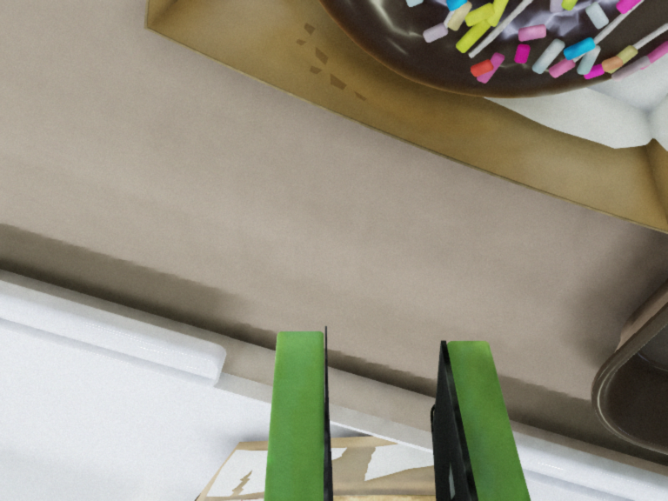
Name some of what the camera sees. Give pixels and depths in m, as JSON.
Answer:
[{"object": "donut packaging", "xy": [229, 483], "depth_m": 0.275}]

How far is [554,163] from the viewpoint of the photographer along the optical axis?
15.1cm

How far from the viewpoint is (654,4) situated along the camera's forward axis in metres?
0.113

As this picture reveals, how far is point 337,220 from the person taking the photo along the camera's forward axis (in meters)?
0.207

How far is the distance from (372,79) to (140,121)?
3.01 inches

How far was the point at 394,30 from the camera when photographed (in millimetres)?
124

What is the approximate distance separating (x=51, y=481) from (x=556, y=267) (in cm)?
30.3

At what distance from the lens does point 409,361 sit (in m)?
0.252

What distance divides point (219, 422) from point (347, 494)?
74 mm

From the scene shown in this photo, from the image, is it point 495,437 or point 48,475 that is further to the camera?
point 48,475

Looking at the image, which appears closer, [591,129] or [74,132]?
[591,129]

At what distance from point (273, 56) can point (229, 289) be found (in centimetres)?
11.5

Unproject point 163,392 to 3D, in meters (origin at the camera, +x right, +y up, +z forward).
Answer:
(-0.075, -0.062, 0.281)

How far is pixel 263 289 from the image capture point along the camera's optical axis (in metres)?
0.235

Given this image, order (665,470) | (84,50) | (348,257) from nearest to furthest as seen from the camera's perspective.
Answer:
1. (84,50)
2. (348,257)
3. (665,470)

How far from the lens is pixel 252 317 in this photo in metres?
0.247

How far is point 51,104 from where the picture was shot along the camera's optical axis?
7.55 inches

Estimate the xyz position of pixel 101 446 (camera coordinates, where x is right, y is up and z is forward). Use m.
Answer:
(-0.118, -0.099, 0.323)
